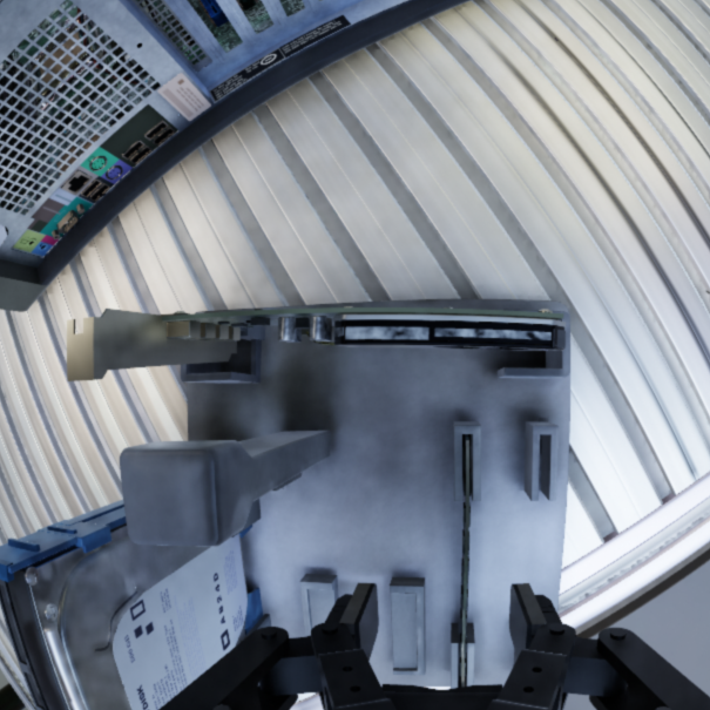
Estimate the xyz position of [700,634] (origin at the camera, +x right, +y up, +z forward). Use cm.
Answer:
(45.5, -36.7, 43.3)

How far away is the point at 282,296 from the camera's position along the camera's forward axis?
262 millimetres

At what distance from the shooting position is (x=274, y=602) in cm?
24.5

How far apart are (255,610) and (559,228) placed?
0.268m

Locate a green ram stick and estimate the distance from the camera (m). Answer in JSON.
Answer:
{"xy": [465, 541], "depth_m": 0.196}

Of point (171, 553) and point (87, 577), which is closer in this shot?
point (87, 577)

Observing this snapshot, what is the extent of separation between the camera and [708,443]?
0.689 ft

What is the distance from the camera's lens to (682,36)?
222mm

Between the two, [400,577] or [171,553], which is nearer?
[171,553]

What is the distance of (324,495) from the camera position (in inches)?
9.52

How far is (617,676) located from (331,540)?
16.7 centimetres

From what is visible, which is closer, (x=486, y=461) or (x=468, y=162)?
(x=486, y=461)

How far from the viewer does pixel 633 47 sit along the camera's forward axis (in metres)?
0.229

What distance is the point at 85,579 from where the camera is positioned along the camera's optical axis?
121mm

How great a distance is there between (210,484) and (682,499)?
23.8 cm

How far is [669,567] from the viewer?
204 millimetres

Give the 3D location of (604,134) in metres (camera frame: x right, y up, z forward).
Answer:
(0.138, 0.137, 0.234)

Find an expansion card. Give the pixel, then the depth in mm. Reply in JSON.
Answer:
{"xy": [201, 344], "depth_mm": 207}

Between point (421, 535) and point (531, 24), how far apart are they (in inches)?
12.59
